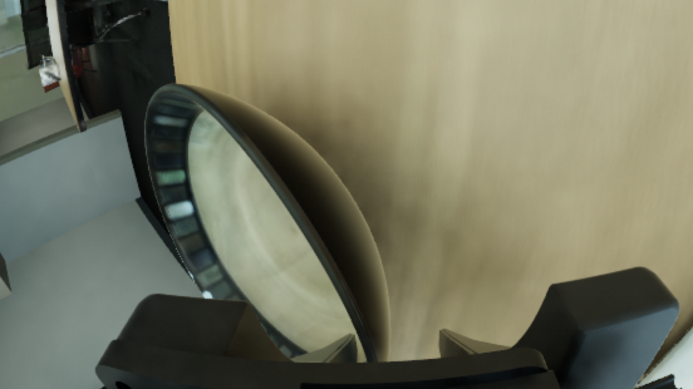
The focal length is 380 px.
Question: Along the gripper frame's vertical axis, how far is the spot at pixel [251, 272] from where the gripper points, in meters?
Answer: down: 0.050

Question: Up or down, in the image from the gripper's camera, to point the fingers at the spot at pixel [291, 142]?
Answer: up

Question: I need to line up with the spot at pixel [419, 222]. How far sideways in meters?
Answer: right: 0.012

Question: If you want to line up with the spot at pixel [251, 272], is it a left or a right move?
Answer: left

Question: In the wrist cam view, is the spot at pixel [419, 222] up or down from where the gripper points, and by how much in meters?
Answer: up: 0.037

